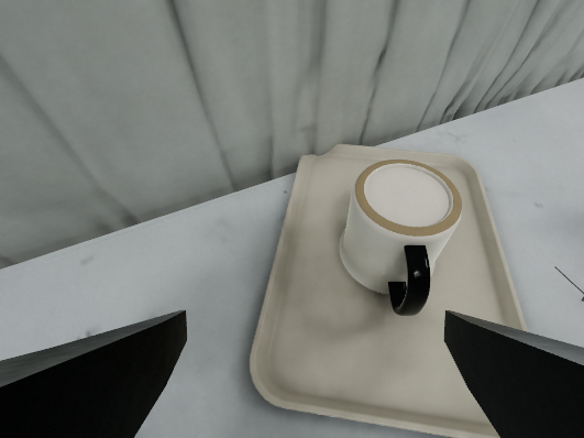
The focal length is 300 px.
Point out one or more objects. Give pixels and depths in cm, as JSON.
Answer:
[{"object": "cream mug", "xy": [404, 204], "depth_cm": 19.1}]

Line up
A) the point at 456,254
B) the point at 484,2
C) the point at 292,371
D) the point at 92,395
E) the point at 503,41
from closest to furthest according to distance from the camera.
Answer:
the point at 92,395 < the point at 292,371 < the point at 456,254 < the point at 484,2 < the point at 503,41

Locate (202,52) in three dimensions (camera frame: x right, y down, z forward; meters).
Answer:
(-0.061, -0.116, 0.213)

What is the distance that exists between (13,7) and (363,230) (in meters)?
0.225

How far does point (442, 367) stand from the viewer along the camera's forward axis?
194 millimetres

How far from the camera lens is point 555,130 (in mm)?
352

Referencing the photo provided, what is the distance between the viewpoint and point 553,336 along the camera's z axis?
0.204 m

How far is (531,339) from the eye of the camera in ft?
0.207

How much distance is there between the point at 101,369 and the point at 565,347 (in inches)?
3.75

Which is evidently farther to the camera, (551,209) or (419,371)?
(551,209)

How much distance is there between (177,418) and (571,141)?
0.482m

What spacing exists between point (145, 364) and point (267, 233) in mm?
198

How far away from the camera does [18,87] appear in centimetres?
19.0

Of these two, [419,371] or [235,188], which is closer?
[419,371]

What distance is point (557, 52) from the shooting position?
37.0cm

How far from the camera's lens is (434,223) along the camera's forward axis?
6.98 inches

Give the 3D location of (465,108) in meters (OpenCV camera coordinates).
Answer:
(0.231, -0.146, 0.382)

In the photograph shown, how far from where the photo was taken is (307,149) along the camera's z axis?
12.55 inches
